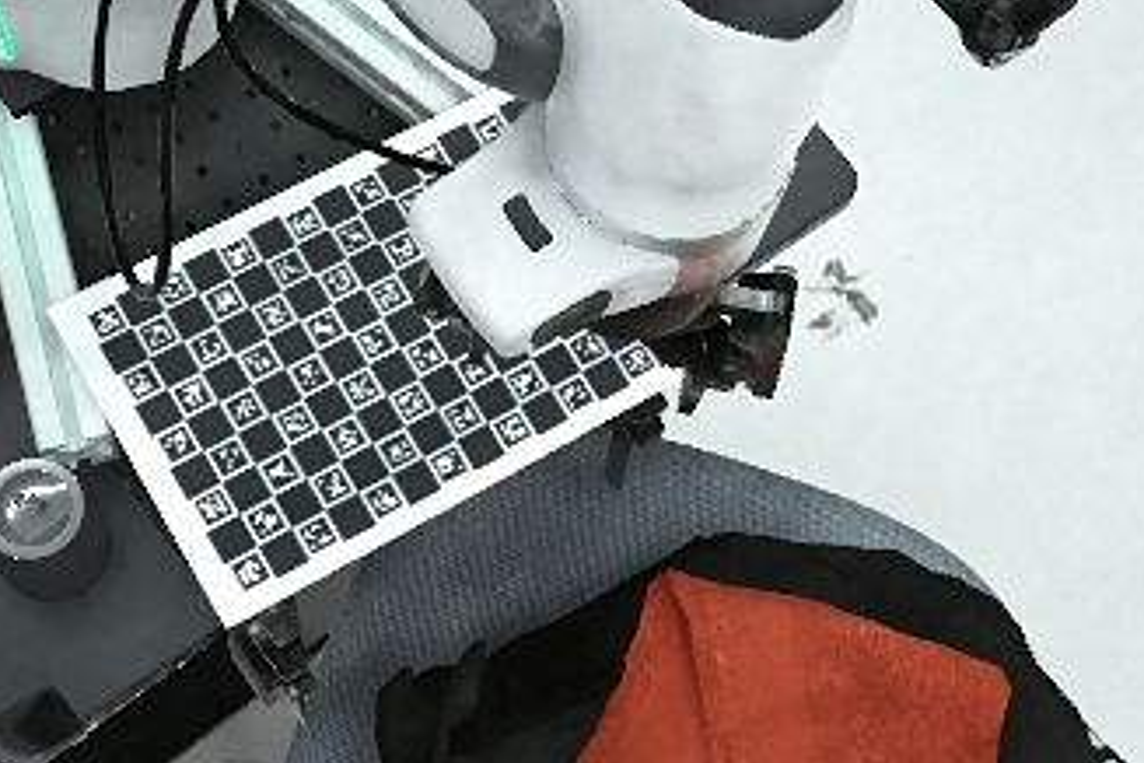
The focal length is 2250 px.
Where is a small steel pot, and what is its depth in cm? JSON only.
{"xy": [75, 572], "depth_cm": 119.4}
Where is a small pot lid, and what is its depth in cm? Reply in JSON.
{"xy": [47, 509], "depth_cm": 116.4}
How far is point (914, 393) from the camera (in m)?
2.164
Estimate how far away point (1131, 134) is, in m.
2.290
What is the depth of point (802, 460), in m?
2.128
